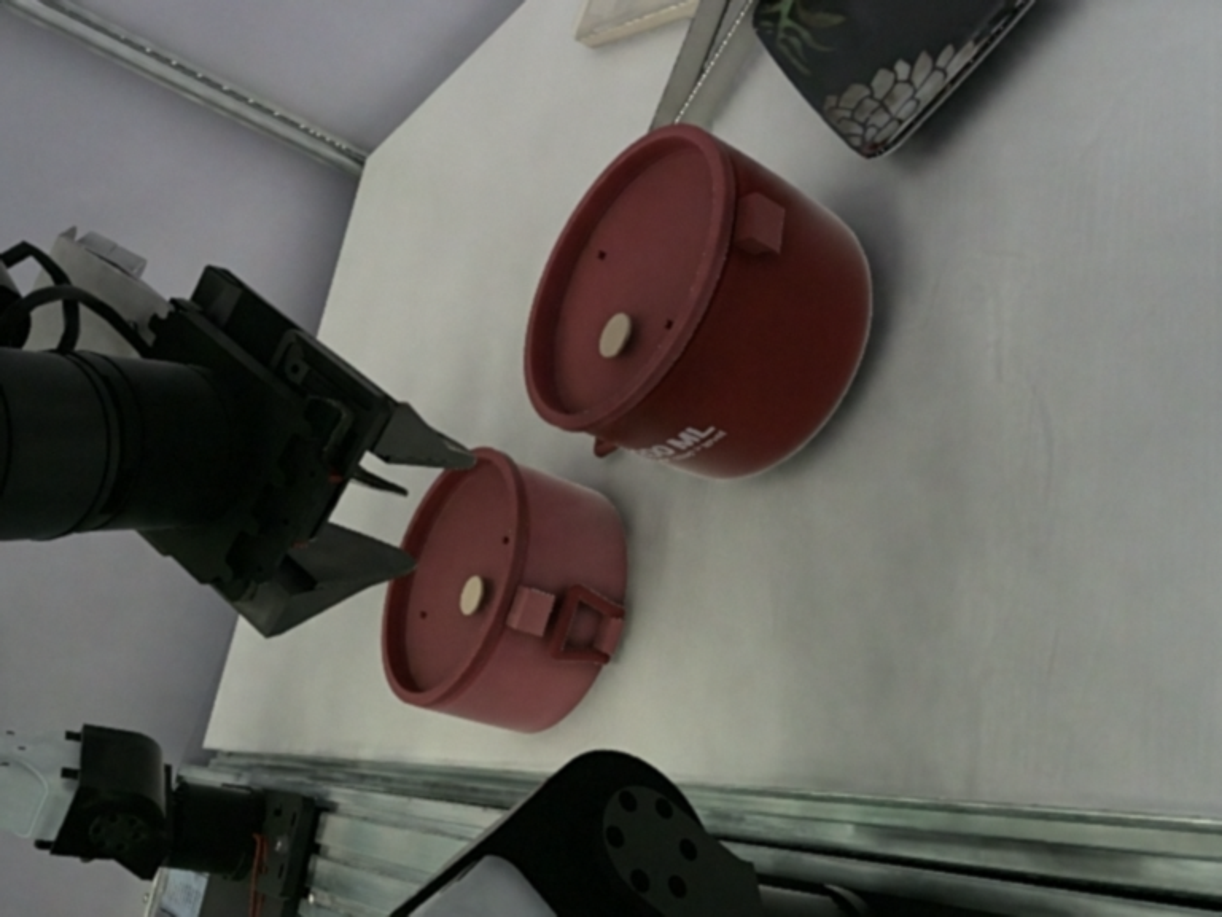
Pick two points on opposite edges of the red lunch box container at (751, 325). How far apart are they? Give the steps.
True span ≈ 13.3 cm
Edges: (689, 472), (810, 197)
Span in pixels = √((810 - 689)² + (472 - 197)²) = 300 px
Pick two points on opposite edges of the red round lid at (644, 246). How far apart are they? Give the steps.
True span ≈ 14.3 cm
Edges: (555, 426), (704, 129)
Span in pixels = √((704 - 555)² + (426 - 129)²) = 332 px
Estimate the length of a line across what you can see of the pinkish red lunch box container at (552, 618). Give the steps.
True span ≈ 13.8 cm
Edges: (498, 727), (592, 490)
Span in pixels = √((592 - 498)² + (727 - 490)²) = 255 px
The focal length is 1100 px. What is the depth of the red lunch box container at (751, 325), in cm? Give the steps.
Depth = focal length × true span / span in pixels = 1100 × 13.3 / 300 = 48.8 cm
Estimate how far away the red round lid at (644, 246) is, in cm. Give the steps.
Depth = focal length × true span / span in pixels = 1100 × 14.3 / 332 = 47.4 cm
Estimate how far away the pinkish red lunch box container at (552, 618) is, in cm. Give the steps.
Depth = focal length × true span / span in pixels = 1100 × 13.8 / 255 = 59.5 cm
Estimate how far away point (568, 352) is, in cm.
53.2
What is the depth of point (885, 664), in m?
0.428
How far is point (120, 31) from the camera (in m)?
1.211
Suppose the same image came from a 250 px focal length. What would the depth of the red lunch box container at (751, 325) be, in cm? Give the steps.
Depth = focal length × true span / span in pixels = 250 × 13.3 / 300 = 11.1 cm
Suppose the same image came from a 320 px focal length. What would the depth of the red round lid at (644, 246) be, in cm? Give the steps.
Depth = focal length × true span / span in pixels = 320 × 14.3 / 332 = 13.8 cm
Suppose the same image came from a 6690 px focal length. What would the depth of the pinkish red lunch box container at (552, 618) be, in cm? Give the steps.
Depth = focal length × true span / span in pixels = 6690 × 13.8 / 255 = 362.0 cm
